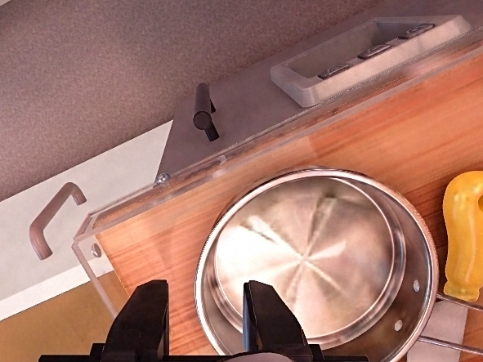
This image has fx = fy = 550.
The left/right gap between the gripper fingers and the spot at pixel (367, 286) measures 3 inches right.
Reaching the spot at pixel (398, 196) means the fingers travel 3 inches right, 1 inch up and 1 inch forward.
The distance from the fingertips to the spot at pixel (343, 324) is 3 inches.
Measured from the camera, the spot at pixel (367, 286) is 10 inches away.
